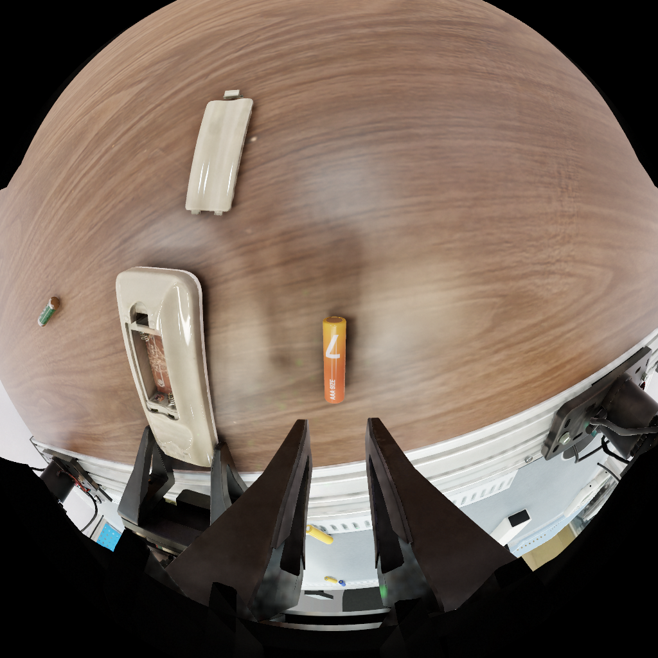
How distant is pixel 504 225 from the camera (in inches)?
3.74

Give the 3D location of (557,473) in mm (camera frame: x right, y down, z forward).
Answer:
(303, 192, 191)

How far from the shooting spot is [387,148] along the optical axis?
0.085 meters

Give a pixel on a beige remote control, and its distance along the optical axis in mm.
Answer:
[166, 349], 96 mm

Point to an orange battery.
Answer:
(335,336)

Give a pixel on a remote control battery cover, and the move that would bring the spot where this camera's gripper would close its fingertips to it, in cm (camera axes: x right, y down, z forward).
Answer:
(218,119), offset (-5.3, -13.5, -2.2)

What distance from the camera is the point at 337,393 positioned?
11.9 cm

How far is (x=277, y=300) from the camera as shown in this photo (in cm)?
11.2

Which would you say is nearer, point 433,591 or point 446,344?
point 433,591

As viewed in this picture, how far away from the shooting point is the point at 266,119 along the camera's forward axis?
0.262 feet

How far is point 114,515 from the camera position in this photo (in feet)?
0.946

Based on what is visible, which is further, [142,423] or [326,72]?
[142,423]

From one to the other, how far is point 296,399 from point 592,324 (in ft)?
0.727

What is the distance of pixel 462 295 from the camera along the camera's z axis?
0.360 ft

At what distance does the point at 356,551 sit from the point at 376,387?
28.3 cm

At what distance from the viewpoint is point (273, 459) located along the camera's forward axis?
0.223 feet

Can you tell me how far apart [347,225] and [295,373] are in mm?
76

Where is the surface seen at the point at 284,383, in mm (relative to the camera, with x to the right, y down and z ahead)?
(-24, 29, 130)

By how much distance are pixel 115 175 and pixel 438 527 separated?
196 millimetres

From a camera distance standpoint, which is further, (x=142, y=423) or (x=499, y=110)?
(x=142, y=423)
